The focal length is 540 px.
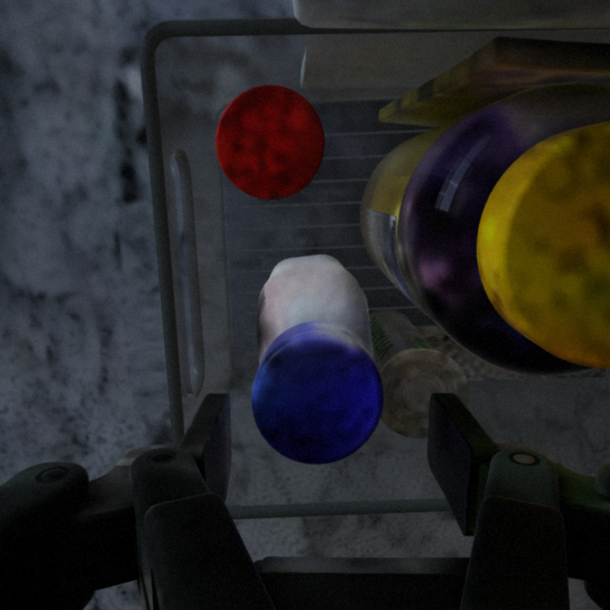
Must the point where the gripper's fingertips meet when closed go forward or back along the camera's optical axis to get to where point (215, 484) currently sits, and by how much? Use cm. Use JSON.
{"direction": "back", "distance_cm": 3.1}

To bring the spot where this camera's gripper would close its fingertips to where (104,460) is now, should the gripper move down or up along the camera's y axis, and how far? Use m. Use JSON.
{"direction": "down", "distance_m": 0.054}

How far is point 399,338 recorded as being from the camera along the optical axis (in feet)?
0.74

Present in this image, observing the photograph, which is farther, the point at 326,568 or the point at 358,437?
the point at 358,437

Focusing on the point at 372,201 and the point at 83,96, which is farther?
the point at 83,96

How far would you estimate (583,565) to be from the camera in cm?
9.9

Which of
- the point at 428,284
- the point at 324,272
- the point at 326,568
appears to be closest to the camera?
the point at 326,568

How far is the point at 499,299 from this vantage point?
124 millimetres

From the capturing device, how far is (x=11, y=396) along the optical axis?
11.60 inches

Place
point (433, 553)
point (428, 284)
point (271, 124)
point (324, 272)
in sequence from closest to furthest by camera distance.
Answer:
point (428, 284)
point (324, 272)
point (271, 124)
point (433, 553)

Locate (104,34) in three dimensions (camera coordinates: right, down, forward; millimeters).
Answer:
(-96, -129, 257)

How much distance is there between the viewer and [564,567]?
0.226ft

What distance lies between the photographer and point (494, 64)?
0.378 ft

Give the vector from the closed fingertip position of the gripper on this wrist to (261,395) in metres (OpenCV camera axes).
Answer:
(-0.019, -0.008, -0.005)

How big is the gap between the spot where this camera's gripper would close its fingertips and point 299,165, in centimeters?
11.0

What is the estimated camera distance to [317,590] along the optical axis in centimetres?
7.2

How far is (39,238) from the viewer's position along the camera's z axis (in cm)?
27.7

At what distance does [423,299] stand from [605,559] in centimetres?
7.5

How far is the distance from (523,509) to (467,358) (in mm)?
196

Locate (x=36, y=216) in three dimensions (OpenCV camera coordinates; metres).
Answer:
(-0.136, -0.045, 0.274)

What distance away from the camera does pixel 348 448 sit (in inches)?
5.99

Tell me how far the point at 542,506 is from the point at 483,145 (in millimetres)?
87

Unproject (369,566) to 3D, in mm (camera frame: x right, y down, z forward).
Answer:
(9, 38, 77)

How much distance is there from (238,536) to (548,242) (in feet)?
0.28

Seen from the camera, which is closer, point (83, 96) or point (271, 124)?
point (271, 124)

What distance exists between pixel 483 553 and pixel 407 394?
131 mm

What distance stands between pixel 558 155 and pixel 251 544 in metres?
0.28
